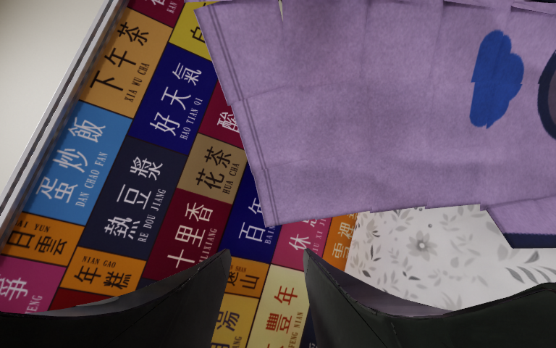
depth of the surface at (170,253)
Report lengths in meters. Round it.
Answer: 0.51
Which one is more distant from the lens: the surface at (376,147) or the surface at (24,286)?
Answer: surface at (24,286)
How far into the scene is the surface at (439,35), counting from the camera, in meters? Round it.
Answer: 0.20
please estimate depth for the surface at (166,203)
Report lengths in meters. Round it.
Answer: 0.52
How far does the surface at (313,16) lie from the point of view of this shot, in meters? Round it.
Answer: 0.18
Find the distance between the surface at (162,187) and the camera. Report lengths in meters. Round it.
Answer: 0.52
